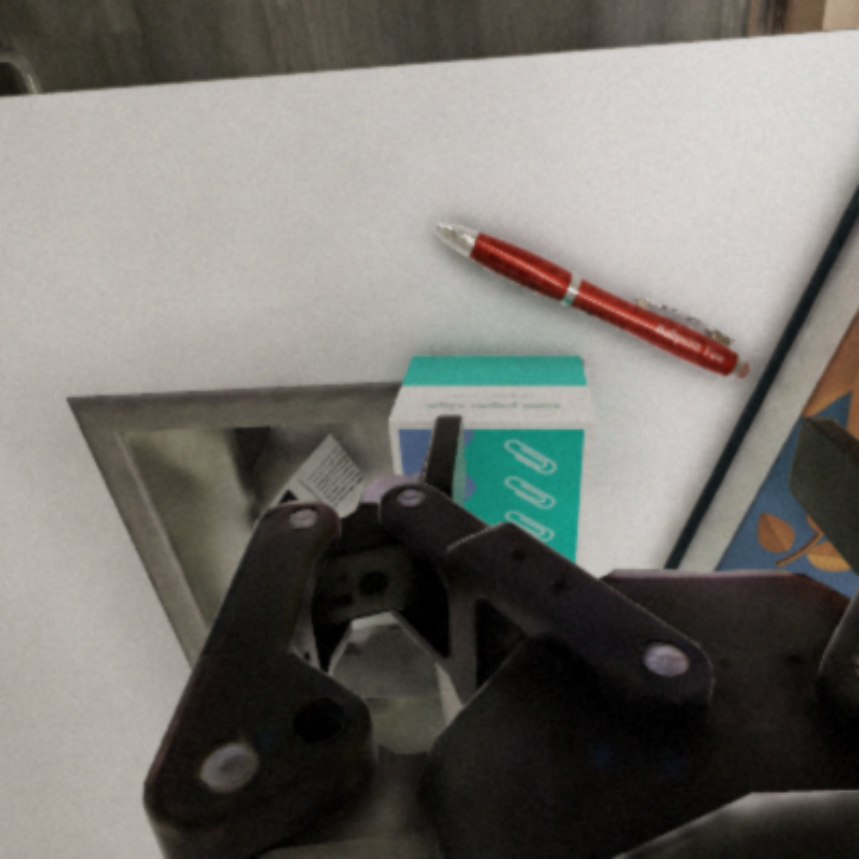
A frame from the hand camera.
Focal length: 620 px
The gripper's remaining advance to be level with the red pen at pixel column 559, row 282 is 77 millimetres.
The arm's lateral step to align the jaws with the red pen at pixel column 559, row 282 is 12 millimetres to the left.
From the fingertips, the distance to point column 31, row 505 comes to 303 millimetres.
